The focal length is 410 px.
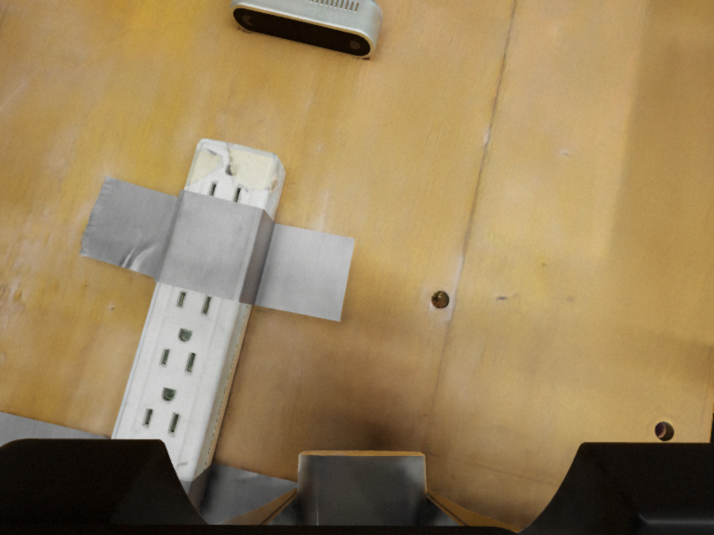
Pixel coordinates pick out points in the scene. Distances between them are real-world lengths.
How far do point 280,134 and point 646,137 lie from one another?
21.0 centimetres

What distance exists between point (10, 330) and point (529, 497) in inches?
11.46

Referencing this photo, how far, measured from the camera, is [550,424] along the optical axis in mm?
215

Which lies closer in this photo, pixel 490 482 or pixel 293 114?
pixel 490 482

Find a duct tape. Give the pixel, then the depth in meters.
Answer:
(218, 249), 0.201 meters

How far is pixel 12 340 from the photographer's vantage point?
0.741ft

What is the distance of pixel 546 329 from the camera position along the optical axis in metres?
0.222

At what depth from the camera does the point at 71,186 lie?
0.238 m

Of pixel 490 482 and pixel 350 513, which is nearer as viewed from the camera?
pixel 350 513

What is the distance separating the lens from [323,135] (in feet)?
0.785

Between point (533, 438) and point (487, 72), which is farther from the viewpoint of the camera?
point (487, 72)

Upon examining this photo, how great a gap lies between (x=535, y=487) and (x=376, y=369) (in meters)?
0.100

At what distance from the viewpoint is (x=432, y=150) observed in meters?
0.237

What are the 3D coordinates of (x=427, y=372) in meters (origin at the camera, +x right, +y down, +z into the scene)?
(0.037, 0.056, 0.220)

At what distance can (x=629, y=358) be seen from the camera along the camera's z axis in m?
0.219

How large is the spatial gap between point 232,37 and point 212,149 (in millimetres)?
88

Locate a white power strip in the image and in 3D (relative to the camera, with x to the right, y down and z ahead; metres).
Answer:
[191,390], at (-0.078, 0.058, 0.194)

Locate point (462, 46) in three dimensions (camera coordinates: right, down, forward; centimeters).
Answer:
(6.3, -13.2, 24.5)

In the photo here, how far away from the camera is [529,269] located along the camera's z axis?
0.226 meters
